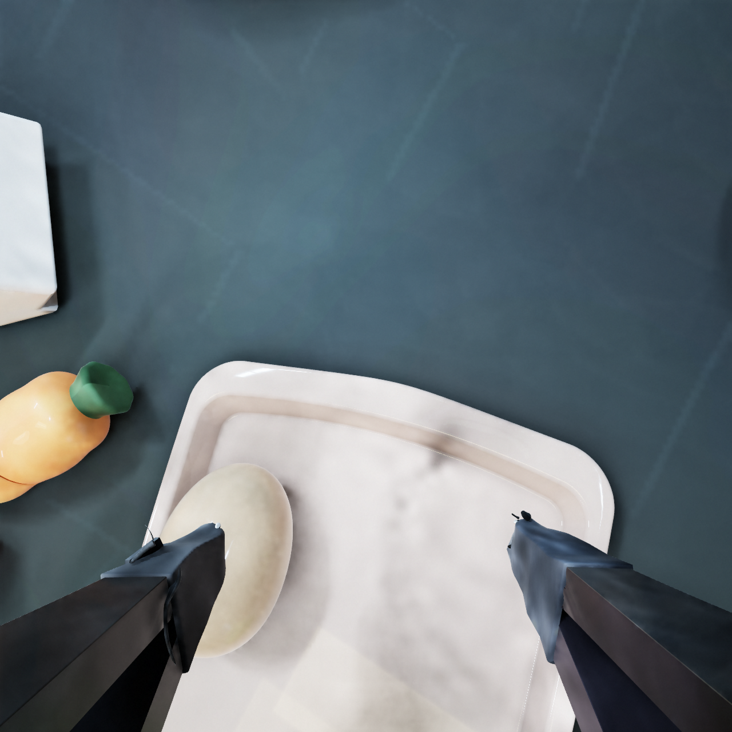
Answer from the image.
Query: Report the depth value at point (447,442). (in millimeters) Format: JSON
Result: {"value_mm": 183}
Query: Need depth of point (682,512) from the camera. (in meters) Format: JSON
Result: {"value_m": 0.176}
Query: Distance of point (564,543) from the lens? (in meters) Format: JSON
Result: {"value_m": 0.112}
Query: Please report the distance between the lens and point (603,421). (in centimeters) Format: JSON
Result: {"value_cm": 18.4}
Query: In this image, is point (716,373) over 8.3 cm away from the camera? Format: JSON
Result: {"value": true}
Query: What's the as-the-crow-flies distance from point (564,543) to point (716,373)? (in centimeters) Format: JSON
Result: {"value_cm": 10.6}
